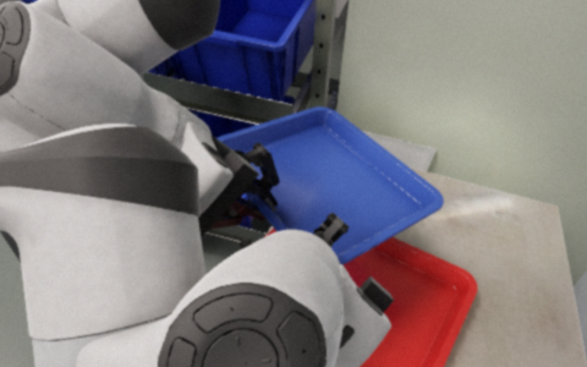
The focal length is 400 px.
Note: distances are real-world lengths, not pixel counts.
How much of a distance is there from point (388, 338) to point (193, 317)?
47.6cm

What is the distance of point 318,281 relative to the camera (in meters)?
0.207

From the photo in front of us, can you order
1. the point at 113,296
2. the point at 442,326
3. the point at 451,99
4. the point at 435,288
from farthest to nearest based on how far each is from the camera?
the point at 451,99
the point at 435,288
the point at 442,326
the point at 113,296

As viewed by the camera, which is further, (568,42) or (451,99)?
(451,99)

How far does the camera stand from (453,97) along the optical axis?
3.571 feet

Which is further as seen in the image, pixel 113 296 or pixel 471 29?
pixel 471 29

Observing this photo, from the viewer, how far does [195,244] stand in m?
0.256

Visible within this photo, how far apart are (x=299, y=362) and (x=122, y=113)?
249mm

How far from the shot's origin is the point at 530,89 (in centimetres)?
100.2

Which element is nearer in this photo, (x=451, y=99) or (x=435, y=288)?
(x=435, y=288)

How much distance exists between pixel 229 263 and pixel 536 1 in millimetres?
1016

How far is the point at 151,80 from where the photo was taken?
1164 mm

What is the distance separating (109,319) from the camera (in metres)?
0.216

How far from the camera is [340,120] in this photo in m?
0.730

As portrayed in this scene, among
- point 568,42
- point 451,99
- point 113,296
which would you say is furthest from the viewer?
point 451,99

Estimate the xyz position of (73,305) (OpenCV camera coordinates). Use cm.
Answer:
(-10.8, 6.1, 21.6)

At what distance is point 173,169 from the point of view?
242 millimetres

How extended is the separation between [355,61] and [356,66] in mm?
15

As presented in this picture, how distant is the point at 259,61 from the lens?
103.8cm

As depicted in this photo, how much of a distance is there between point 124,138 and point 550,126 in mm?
1152

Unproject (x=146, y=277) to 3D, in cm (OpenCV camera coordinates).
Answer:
(-7.6, 5.0, 22.4)

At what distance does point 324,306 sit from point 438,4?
0.979 meters

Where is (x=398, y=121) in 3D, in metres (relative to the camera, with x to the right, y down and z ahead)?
(0.326, -0.189, 1.196)
